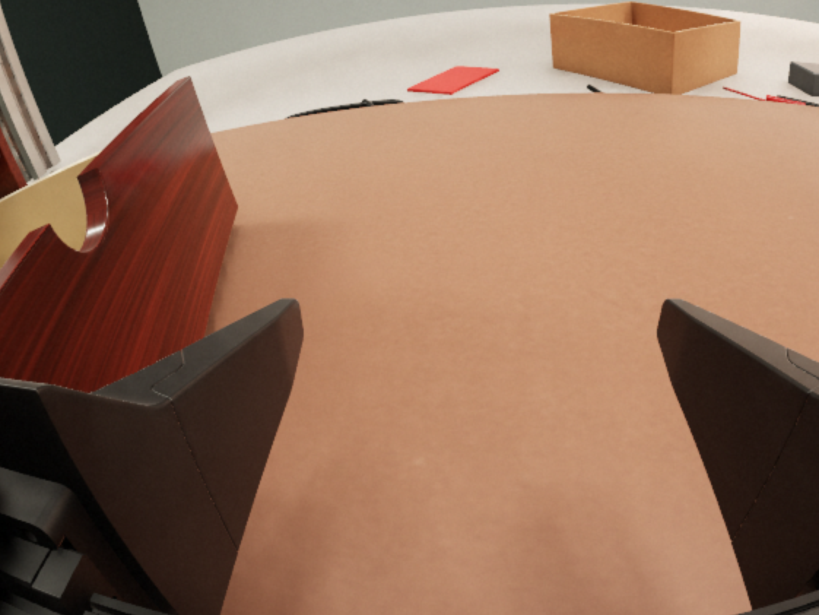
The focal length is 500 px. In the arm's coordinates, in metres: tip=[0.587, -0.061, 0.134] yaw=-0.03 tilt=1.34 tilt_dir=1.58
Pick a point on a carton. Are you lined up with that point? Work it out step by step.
Carton: at (653, 50)
Going straight down, the gripper lands at: (501, 473)
Offset right in the image ≈ 0.192 m
Offset up in the image ≈ 0.405 m
Image right, in the arm's axes = (cos(yaw), sin(yaw)) = (cos(-0.03), sin(-0.03)) = (1.000, -0.030)
Image up, in the arm's axes = (-sin(yaw), cos(yaw)) = (0.030, 1.000)
Move = offset right × image right + offset up × image up = 0.192 × (1.000, -0.030) + 0.405 × (0.030, 1.000) = (0.204, 0.399) m
Target = tip + move = (0.587, -0.061) + (0.204, 0.399) = (0.791, 0.338) m
Distance to move = √(0.204² + 0.399²) = 0.448 m
Lined up (within 0.02 m)? 0.448 ≥ 0.02, so no
